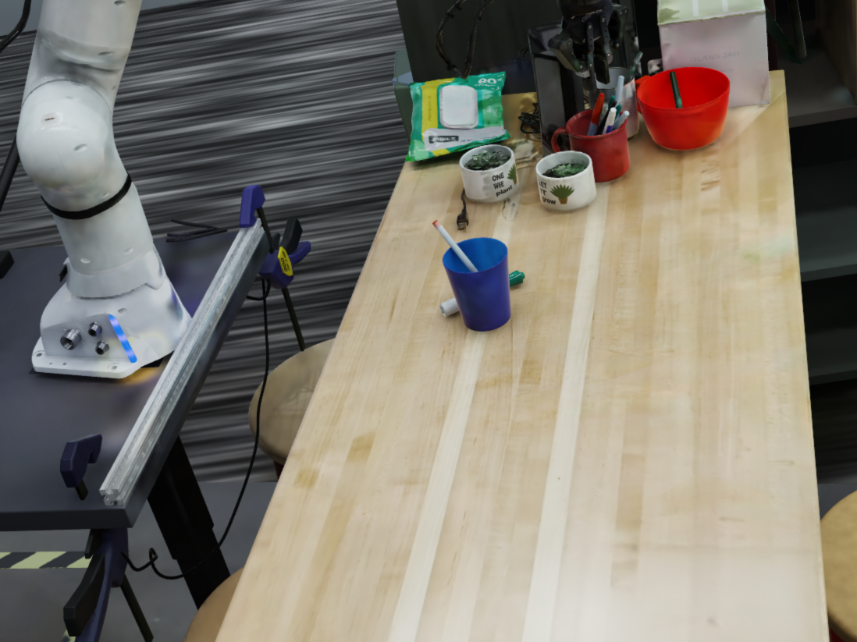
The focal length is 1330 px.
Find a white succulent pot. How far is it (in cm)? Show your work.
Position in the image: (492, 170)
Opposite edges: (462, 178), (516, 169)
Span in pixels = √((516 − 462)² + (178 − 169)²) = 55 px
True span ≈ 8.0 cm
Distance from the camera = focal length × true span ÷ span in pixels = 1330 × 8.0 ÷ 55 = 193.5 cm
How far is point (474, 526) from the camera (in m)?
1.387
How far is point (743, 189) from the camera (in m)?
1.854
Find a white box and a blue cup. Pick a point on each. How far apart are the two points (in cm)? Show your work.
White box: pixel (716, 14), depth ≈ 197.9 cm
Blue cup: pixel (474, 303), depth ≈ 164.4 cm
Difference across the image ≈ 55.8 cm
Depth difference = 197.9 − 164.4 = 33.5 cm
Total distance = √(difference across the image² + depth difference²) = √(55.8² + 33.5²) = 65.1 cm
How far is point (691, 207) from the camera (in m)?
1.839
